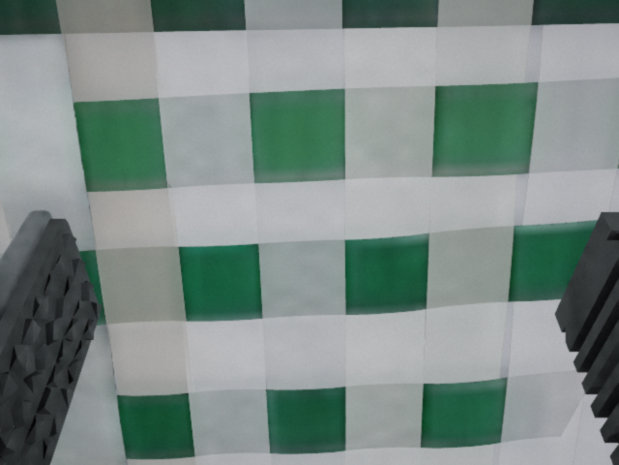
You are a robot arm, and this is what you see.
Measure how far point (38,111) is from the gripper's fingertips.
around 2.6 inches
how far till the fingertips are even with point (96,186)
around 1.0 inches
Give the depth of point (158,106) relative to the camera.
around 4.4 inches
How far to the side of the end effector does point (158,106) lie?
1.3 inches left
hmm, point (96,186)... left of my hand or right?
left
